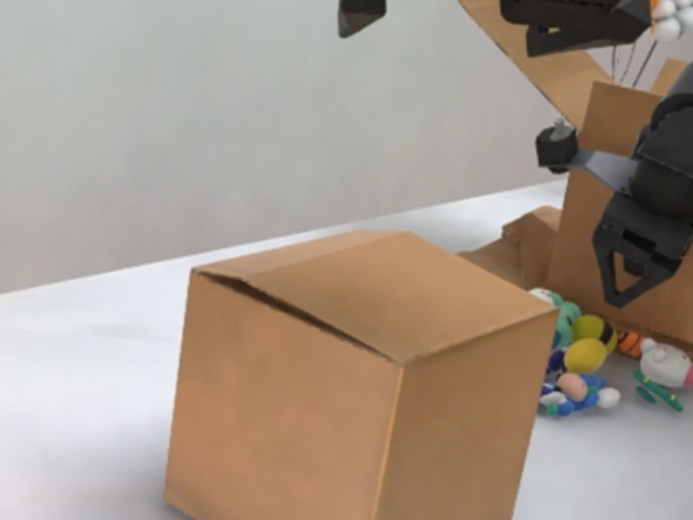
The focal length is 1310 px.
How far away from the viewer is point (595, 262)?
1175 mm

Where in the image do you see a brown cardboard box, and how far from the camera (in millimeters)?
(300, 412), 706 millimeters

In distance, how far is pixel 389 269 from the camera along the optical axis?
769 millimetres

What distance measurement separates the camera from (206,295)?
73.6 centimetres

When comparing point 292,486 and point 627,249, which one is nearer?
point 292,486

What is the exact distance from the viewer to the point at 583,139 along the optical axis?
115.5 centimetres

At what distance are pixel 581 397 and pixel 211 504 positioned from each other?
366mm

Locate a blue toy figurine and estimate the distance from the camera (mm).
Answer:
(572, 392), 1016 mm

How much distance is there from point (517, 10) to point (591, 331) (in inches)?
22.57

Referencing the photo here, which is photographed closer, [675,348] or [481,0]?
[675,348]

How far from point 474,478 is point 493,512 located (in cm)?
4.6

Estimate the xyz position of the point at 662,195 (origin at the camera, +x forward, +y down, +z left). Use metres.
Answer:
(0.994, -0.048, -0.233)

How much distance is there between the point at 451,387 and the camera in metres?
0.705

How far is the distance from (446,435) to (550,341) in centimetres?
10.1

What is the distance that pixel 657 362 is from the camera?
109.7 centimetres

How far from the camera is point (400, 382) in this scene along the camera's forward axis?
662 millimetres

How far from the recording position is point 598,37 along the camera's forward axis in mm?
628

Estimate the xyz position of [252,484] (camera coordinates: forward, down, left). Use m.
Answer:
(0.738, 0.127, 0.053)

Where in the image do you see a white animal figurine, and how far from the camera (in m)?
(665, 361), 1.096 m

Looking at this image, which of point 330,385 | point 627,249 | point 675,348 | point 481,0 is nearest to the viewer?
point 330,385
